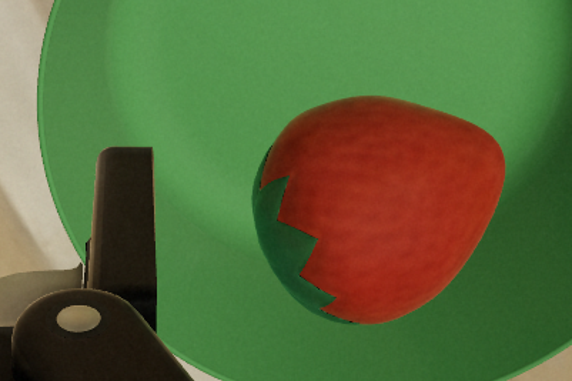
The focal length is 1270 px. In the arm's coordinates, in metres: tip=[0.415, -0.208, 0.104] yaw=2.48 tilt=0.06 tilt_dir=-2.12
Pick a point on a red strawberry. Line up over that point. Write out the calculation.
Red strawberry: at (370, 256)
Going straight down, the gripper lands at: (289, 1)
Gap right in the picture ≈ 0.012 m
Gap up in the picture ≈ -0.036 m
Picture right, in the arm's axes = (cos(yaw), sin(yaw)) = (cos(2.48), sin(2.48)) = (-0.789, 0.614)
Picture up, in the arm's axes = (-sin(yaw), cos(yaw)) = (-0.614, -0.789)
Move = gap right · picture right + gap up · picture up = 0.012 · (-0.789, 0.614) + (-0.036) · (-0.614, -0.789) = (0.013, 0.036) m
New position = tip + move = (0.415, -0.208) + (0.013, 0.036) = (0.428, -0.172) m
Distance to move = √(0.013² + 0.036²) = 0.038 m
Lined up to begin with (within 0.02 m)? 0.038 ≥ 0.02, so no
